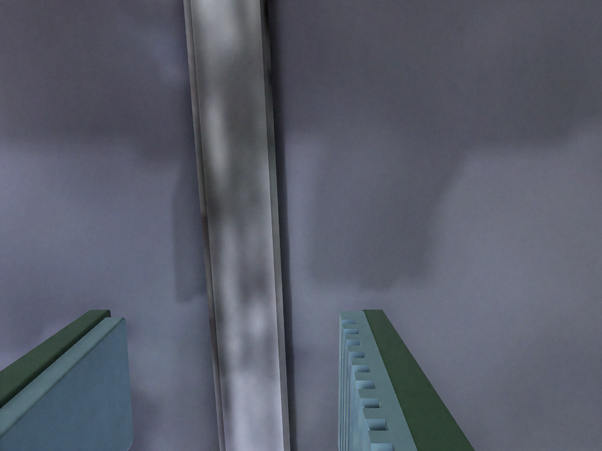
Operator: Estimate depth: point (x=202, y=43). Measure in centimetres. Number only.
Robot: 9.4
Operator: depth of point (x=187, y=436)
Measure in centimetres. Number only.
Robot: 11.8
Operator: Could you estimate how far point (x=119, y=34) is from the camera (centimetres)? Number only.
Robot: 10.2
